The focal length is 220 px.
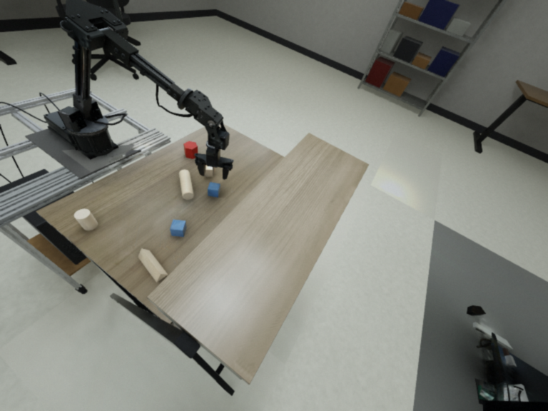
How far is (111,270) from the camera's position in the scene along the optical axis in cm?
48.4

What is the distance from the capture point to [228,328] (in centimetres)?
33.8

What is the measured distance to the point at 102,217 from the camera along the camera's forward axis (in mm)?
557

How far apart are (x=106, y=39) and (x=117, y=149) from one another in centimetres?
35.0

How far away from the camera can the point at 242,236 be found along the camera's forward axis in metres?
0.443

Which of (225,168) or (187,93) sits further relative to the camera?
(225,168)

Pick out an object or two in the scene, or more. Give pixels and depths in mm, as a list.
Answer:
- cream triangular block [151, 265]: 491 mm
- upright cylinder [88, 218]: 507 mm

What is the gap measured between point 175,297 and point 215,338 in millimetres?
88

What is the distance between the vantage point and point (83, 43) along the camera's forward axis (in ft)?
1.349

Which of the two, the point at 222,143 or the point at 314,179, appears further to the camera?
the point at 314,179

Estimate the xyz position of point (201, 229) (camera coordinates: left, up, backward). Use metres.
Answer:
(0.191, -0.063, -0.593)

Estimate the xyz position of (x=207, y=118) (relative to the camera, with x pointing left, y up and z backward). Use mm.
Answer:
(149, 195, -501)

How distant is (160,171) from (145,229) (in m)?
0.210

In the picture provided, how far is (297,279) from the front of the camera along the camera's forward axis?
16.17 inches

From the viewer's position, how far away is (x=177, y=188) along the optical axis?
0.663 metres

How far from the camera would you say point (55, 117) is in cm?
66.3

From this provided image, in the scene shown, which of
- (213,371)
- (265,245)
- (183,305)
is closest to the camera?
(183,305)

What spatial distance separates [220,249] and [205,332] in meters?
0.137
